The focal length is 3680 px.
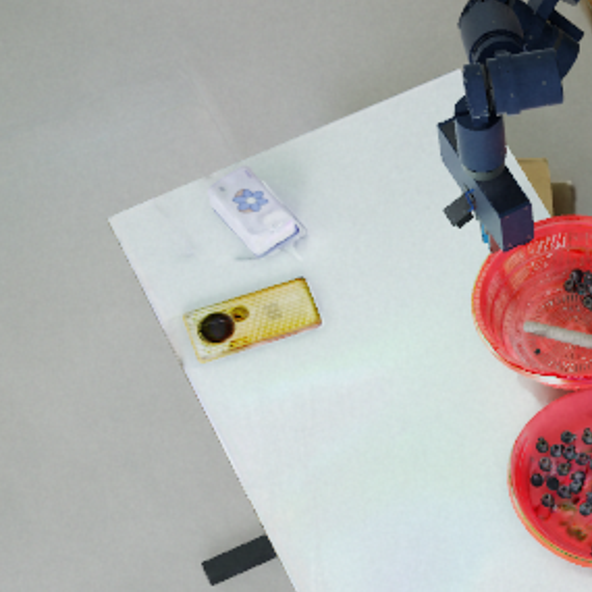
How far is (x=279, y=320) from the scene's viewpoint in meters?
4.635

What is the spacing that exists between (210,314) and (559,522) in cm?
53.2

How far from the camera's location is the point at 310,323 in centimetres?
462.9

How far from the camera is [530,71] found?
165.33 inches

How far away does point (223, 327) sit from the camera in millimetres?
4635

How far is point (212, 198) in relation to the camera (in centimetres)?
471.8

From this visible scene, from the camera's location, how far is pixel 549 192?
206.44 inches

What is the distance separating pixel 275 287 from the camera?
4664mm

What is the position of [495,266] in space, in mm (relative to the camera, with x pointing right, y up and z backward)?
(248, 36, -4571)

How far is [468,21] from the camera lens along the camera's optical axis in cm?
437.2

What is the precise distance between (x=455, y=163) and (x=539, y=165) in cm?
89.9

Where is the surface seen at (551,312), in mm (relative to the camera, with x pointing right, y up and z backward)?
(320, -21, -4610)

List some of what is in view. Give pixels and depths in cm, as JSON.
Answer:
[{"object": "yellow phone", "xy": [233, 335], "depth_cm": 462.9}, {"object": "red basin", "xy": [549, 516], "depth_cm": 445.3}, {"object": "red basket", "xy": [493, 291], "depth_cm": 457.9}, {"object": "tissue pack", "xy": [273, 231], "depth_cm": 467.0}]
